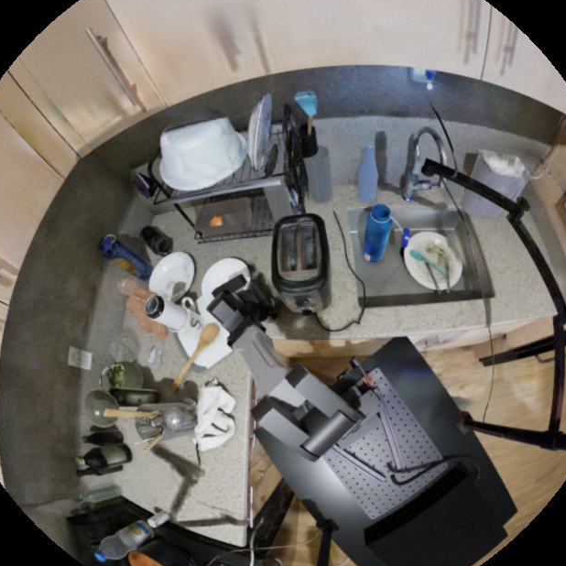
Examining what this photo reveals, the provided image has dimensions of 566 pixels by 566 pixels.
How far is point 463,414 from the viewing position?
54.4 cm

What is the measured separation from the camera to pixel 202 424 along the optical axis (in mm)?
598

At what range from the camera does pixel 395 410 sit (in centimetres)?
60.6

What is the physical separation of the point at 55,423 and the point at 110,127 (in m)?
0.94

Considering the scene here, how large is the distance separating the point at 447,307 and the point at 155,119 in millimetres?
1165

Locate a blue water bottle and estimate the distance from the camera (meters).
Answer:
[375,238], 0.767 meters

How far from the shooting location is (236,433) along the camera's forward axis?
62.8cm

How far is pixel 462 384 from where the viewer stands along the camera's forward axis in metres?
1.22

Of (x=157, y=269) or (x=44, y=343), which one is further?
(x=157, y=269)

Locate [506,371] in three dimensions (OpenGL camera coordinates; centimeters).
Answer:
(165.2, -65.9, -113.2)

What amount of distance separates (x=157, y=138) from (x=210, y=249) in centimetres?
49.5

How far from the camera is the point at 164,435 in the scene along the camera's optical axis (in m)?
0.50

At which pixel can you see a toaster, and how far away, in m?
[304,290], 0.568 m

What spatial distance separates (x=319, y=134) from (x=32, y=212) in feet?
2.84

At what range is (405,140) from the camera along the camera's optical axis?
667 millimetres

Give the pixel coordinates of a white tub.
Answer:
(196, 139)

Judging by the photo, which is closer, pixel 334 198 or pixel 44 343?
pixel 44 343

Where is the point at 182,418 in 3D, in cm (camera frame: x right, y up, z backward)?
(-26.0, -35.2, -51.6)

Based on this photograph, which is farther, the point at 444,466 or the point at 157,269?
the point at 157,269

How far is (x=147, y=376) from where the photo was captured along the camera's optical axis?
765mm

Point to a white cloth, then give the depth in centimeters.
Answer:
(209, 408), 63.9 centimeters
